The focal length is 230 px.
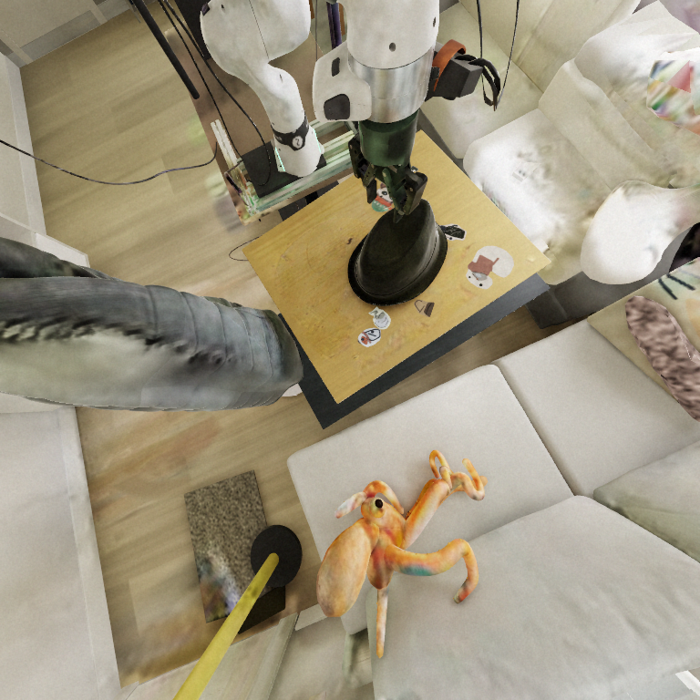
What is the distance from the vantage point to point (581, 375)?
0.96 metres

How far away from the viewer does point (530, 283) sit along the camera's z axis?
1057 millimetres

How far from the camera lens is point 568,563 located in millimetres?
680

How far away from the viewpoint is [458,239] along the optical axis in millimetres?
582

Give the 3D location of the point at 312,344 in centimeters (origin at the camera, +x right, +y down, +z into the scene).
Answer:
(-9.4, -1.2, 58.0)

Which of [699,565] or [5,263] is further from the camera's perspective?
[699,565]

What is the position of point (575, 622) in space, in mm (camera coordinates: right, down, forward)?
(556, 670, 575)

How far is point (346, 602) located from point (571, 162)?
2.01 meters

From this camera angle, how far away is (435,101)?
132.9 cm

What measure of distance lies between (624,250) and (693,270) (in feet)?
0.65

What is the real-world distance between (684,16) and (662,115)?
54.6cm

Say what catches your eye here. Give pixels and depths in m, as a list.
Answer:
- black hat (403,260): 0.466 m
- grey coat (124,335): 0.319 m
- white pillow (642,231): 0.848 m
- brown cushion (674,371): 0.827 m

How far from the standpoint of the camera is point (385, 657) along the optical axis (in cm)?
68.1

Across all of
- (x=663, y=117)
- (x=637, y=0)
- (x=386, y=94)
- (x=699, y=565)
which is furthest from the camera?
(x=637, y=0)

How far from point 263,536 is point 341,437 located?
2.877 ft

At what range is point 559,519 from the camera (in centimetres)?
81.3

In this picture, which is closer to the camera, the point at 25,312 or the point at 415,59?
the point at 415,59

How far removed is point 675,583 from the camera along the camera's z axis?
0.56 metres
